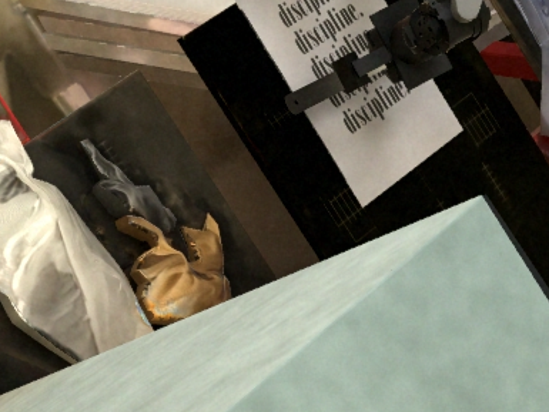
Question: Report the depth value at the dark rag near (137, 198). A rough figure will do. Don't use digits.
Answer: two hundred thirty-eight centimetres

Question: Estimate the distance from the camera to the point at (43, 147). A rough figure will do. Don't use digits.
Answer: two hundred thirty-seven centimetres

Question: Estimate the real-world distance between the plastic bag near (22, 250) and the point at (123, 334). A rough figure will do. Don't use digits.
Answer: fifteen centimetres

